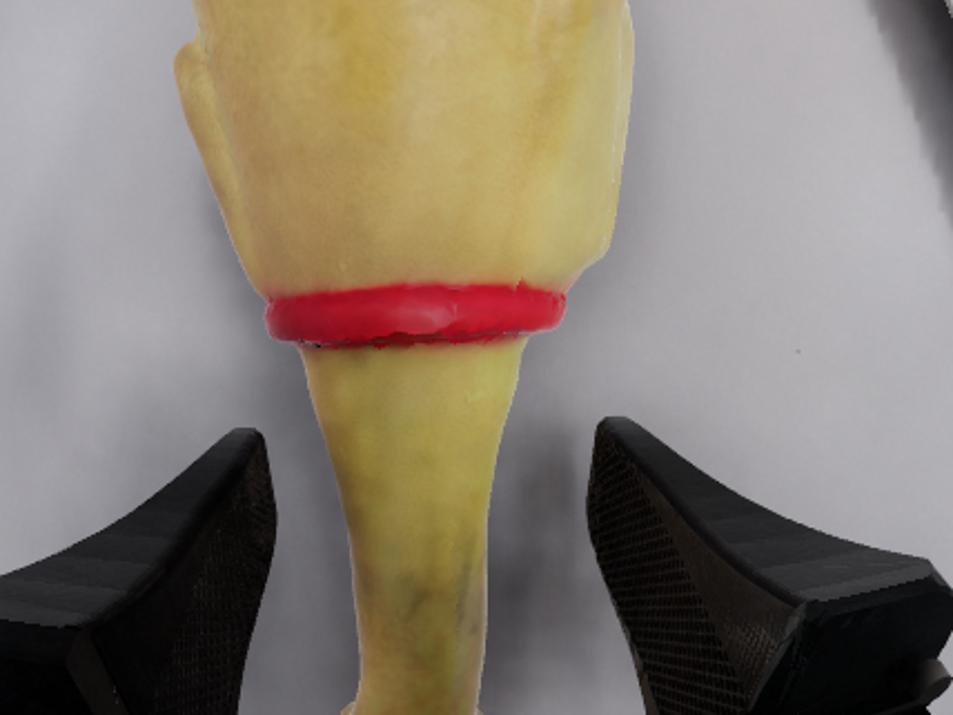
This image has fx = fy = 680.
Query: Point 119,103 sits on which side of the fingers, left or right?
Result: left
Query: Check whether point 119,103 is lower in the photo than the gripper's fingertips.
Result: no
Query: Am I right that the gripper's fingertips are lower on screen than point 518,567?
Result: no
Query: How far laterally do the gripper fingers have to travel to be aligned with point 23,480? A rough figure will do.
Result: left: 6 in
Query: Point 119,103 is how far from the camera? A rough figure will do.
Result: about 7 in
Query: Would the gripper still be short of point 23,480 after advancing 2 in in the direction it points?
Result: yes
